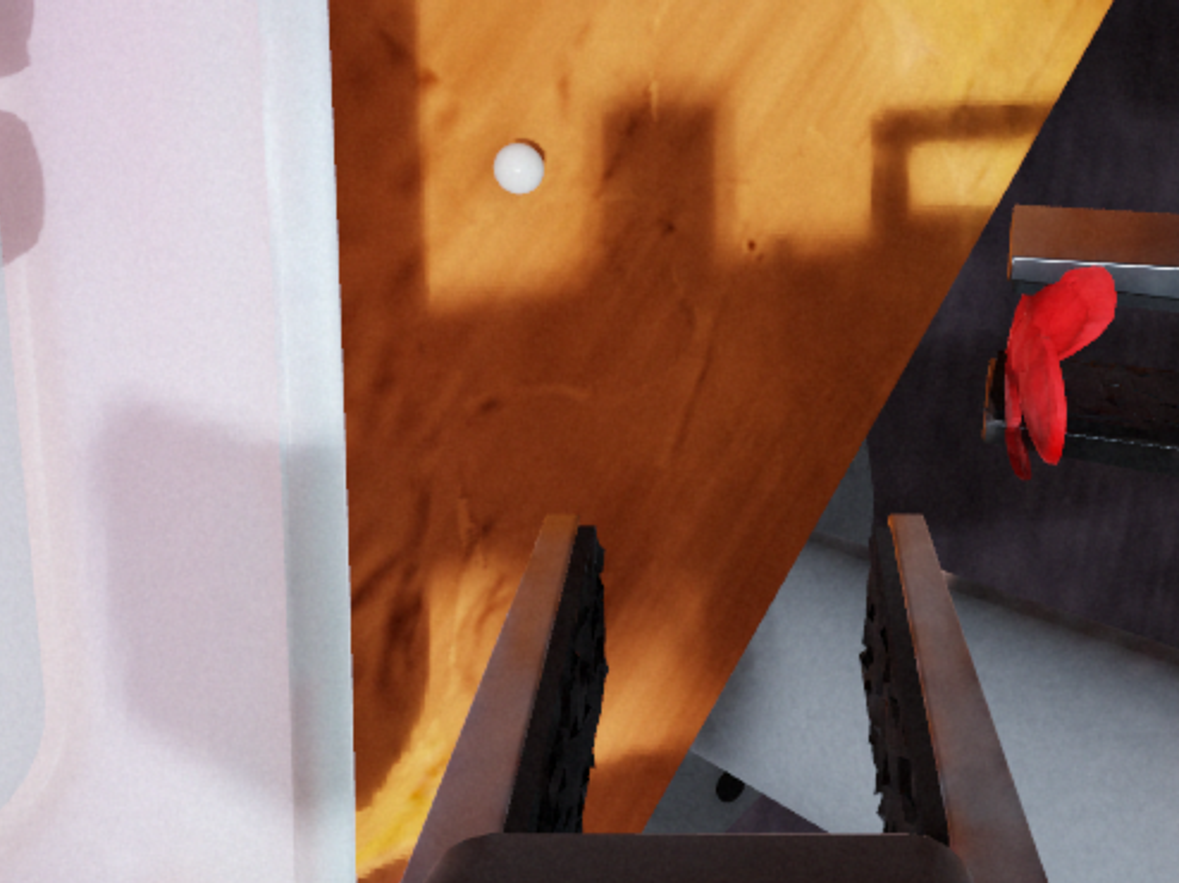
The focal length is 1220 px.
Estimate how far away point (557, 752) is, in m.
0.115
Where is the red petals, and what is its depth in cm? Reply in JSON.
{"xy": [1082, 297], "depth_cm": 17.3}
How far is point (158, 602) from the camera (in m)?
0.206
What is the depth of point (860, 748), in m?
0.598
